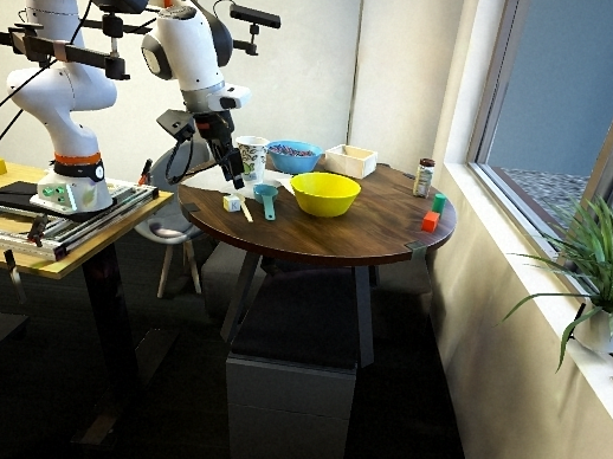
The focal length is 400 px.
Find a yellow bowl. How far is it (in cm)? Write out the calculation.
Pixel: (315, 200)
Endpoints: (295, 195), (356, 195)
Apparent size = 356 − 295 = 61 px
True size ≈ 14.4 cm
Depth = focal length × true size ÷ apparent size = 400 × 14.4 ÷ 61 = 94.4 cm
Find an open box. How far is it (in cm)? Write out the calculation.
Pixel: (356, 160)
Endpoints: (325, 155), (375, 167)
Apparent size = √((375 − 325)² + (167 − 155)²) = 51 px
True size ≈ 17.2 cm
Depth = focal length × true size ÷ apparent size = 400 × 17.2 ÷ 51 = 134.9 cm
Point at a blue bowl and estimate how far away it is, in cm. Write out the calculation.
Pixel: (297, 163)
Endpoints: (271, 157), (319, 157)
Apparent size = 319 − 271 = 48 px
True size ≈ 14.5 cm
Depth = focal length × true size ÷ apparent size = 400 × 14.5 ÷ 48 = 120.8 cm
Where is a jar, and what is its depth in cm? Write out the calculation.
Pixel: (421, 191)
Endpoints: (419, 197), (426, 166)
Apparent size = √((426 − 419)² + (197 − 166)²) = 32 px
True size ≈ 9.1 cm
Depth = focal length × true size ÷ apparent size = 400 × 9.1 ÷ 32 = 113.8 cm
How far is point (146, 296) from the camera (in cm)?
232.7
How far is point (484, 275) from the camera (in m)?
1.563
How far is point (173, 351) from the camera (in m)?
1.925
